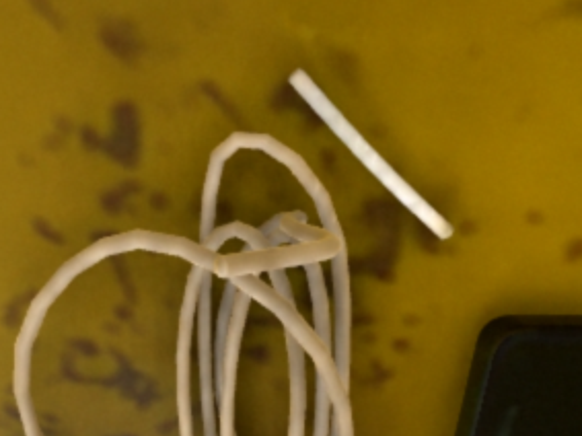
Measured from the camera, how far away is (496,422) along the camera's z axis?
0.493ft

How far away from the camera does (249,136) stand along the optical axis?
4.40 inches

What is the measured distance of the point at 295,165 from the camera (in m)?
0.11

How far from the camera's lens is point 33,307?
0.318 ft

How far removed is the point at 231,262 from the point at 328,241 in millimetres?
18

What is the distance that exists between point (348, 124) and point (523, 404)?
78mm

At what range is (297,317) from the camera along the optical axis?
3.84 inches

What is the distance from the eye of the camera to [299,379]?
118 millimetres

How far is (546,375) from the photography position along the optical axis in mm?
148

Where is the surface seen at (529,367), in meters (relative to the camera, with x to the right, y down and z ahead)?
(0.052, 0.034, 0.147)

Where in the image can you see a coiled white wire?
(328,237)

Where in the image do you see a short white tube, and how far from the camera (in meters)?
[344, 132], 0.127 meters

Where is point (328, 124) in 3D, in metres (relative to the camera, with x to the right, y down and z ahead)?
(0.006, -0.018, 0.127)

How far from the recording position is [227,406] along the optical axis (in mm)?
132
